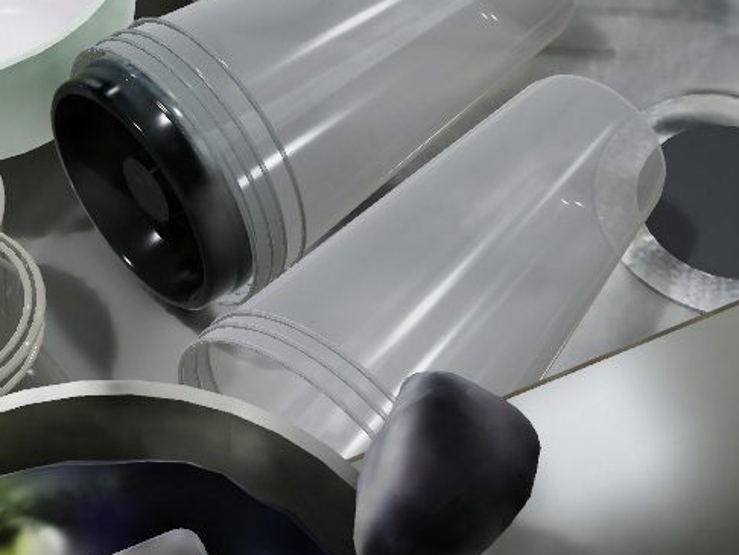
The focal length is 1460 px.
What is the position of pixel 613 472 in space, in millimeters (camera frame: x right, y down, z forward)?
(52, 42, 312)

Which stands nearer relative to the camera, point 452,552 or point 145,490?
point 452,552

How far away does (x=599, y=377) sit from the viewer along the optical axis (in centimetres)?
32.4

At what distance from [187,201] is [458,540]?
10.27 inches

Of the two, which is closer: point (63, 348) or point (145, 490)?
point (145, 490)

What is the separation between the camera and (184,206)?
0.479m

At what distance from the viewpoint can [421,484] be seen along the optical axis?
0.233 meters

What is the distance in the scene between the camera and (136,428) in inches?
10.69

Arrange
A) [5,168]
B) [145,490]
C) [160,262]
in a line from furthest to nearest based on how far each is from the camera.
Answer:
[5,168] → [160,262] → [145,490]

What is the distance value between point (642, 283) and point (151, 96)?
203mm

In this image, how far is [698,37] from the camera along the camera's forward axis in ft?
2.068

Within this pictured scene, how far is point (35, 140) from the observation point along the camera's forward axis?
21.96 inches

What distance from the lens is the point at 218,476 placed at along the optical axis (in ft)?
0.869

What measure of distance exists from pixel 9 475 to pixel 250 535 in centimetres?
4.6

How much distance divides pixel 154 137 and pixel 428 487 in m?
0.267

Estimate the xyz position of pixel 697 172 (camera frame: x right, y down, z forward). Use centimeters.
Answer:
(13.2, -4.2, 58.8)

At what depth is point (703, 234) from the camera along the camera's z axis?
57.2 centimetres
